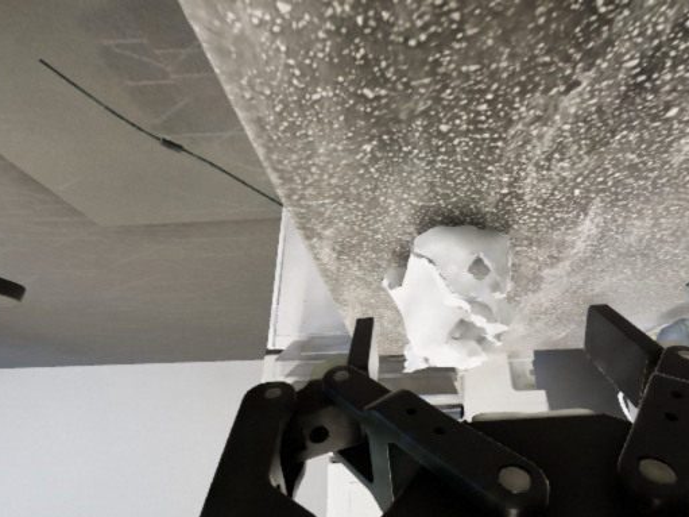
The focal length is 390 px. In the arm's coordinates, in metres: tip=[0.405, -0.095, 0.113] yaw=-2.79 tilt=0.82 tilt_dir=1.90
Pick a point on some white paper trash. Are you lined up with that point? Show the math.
White paper trash: at (429, 309)
Spot straight below the gripper: (456, 162)
Offset right in the image ≈ -0.013 m
Offset up in the image ≈ -0.080 m
Image right, in the arm's axes = (cos(yaw), sin(yaw)) = (cos(-2.79), sin(-2.79)) = (-0.939, -0.344)
Image up, in the arm's axes = (-sin(yaw), cos(yaw)) = (0.344, -0.939)
Move = offset right · image right + offset up · image up = -0.013 · (-0.939, -0.344) + (-0.080) · (0.344, -0.939) = (-0.015, 0.080) m
New position = tip + move = (0.405, -0.095) + (-0.015, 0.080) = (0.390, -0.015) m
Distance to move = √((-0.015)² + 0.080²) = 0.081 m
Lined up (within 0.02 m)? 0.081 ≥ 0.02, so no
